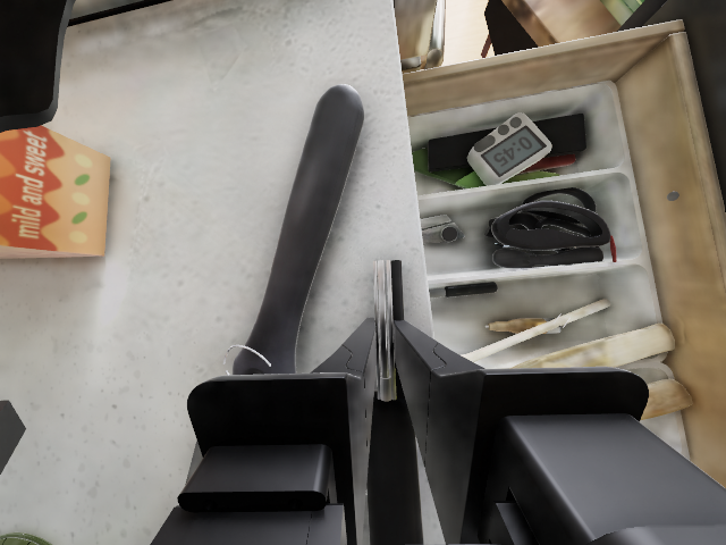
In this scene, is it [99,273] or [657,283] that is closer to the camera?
[99,273]

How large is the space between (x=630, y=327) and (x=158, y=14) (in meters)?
0.494

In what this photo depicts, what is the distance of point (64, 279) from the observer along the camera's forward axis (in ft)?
0.484

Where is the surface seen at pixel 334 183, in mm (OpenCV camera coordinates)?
(-15, -47, 113)

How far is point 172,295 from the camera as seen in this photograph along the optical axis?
138mm

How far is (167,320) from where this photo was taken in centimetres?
13.8

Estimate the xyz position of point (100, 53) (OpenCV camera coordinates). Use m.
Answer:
(-0.189, -0.157, 0.155)

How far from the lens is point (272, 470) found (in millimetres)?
37

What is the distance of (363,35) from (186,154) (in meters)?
0.137

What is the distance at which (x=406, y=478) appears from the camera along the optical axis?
96mm

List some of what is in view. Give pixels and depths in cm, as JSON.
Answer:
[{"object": "black knife sheath", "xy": [454, 148], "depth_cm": 26.1}, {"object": "digital timer", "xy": [509, 154], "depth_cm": 23.6}, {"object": "black-handled utensil", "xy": [345, 108], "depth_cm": 11.4}]

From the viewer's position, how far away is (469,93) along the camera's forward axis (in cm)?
22.2

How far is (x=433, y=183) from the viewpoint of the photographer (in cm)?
27.9

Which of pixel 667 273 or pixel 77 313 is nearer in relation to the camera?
pixel 77 313

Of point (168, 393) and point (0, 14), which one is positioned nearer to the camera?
point (0, 14)

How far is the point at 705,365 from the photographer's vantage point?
0.182 meters

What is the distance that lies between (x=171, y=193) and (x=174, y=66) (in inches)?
3.52

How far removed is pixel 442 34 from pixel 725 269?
360 millimetres
